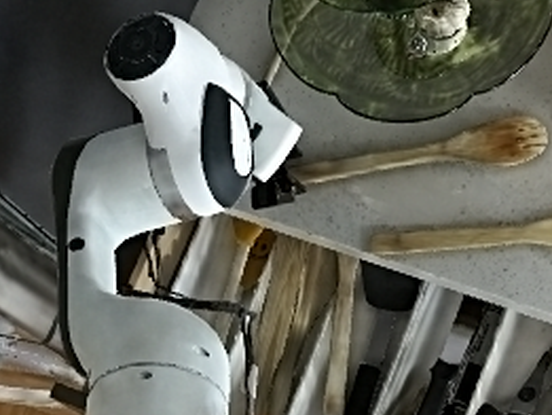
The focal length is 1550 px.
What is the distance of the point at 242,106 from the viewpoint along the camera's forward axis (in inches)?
55.25

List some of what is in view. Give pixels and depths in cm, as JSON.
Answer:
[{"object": "black turner", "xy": [388, 284], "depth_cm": 177.2}, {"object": "wooden spoon", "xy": [493, 142], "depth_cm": 165.9}]

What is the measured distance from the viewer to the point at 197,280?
6.088 ft

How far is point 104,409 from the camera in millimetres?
1169

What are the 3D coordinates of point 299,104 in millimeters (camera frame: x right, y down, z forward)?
(26, -114, 1732)

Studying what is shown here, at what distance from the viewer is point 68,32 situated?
154.9cm

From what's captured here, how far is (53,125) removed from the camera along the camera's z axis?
1.579 meters

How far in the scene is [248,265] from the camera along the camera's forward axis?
1.842m

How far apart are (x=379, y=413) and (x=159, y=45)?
561 mm

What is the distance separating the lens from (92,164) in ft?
4.523

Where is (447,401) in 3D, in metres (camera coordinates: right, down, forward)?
(0.193, 0.218, 1.733)

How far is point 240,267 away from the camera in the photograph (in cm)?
181.4
